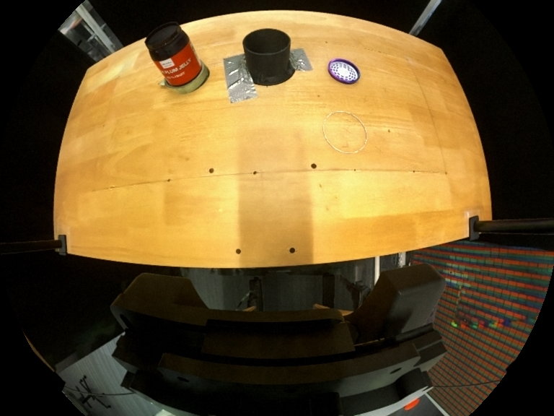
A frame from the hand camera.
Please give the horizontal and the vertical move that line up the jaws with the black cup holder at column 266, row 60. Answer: Move 0.024 m left and 0.263 m up.
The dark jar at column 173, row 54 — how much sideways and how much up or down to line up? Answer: Shift it 0.164 m left and 0.276 m up.
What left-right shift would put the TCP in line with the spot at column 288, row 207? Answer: That's 0.009 m right.
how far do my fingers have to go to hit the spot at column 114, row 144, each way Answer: Roughly 0.347 m left, 0.151 m up and 0.211 m forward.
